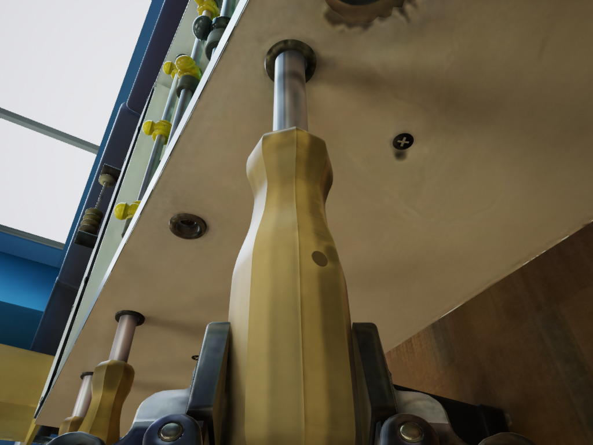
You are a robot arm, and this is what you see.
depth of the spot at pixel column 463, row 386: 1085 mm.
the spot at pixel column 463, row 167 camera depth: 303 mm.
additional distance the spot at pixel column 511, row 167 beyond the spot at pixel column 234, row 37: 68 mm.
the spot at pixel column 519, row 292–the spot at pixel column 511, row 167 distance: 841 mm.
point-to-point distance the spot at pixel column 463, row 386–the spot at pixel column 234, row 37: 1063 mm.
the spot at pixel column 519, row 292 distance from viewpoint: 1039 mm.
camera depth of the spot at pixel column 584, row 183: 316 mm.
